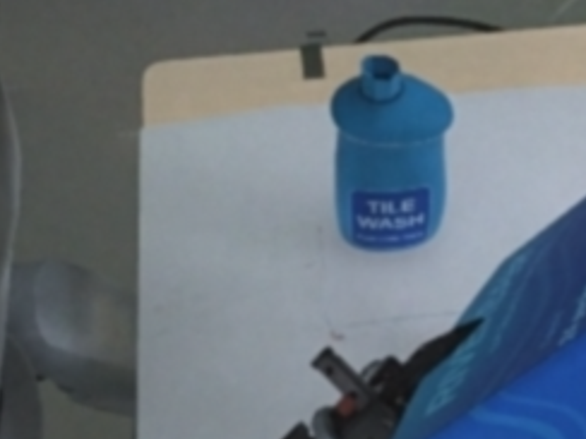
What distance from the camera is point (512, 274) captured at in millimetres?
643

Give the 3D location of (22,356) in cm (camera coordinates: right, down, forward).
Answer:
(-19.5, 9.9, 78.5)

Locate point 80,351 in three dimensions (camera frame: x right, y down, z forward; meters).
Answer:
(-0.167, 0.105, 0.851)

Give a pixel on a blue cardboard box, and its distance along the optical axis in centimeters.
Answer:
[517,437], 47.8 centimeters

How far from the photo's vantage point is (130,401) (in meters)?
0.94

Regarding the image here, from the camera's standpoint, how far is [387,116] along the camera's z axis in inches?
26.42

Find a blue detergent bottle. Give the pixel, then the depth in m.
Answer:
(378,140), 0.681 m

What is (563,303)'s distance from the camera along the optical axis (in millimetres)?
510

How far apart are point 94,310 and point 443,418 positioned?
429 mm

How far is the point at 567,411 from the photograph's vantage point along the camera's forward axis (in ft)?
1.51

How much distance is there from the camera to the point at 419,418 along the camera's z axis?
542 mm

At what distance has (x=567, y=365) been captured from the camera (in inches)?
17.74

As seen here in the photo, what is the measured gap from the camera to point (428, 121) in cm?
67.9
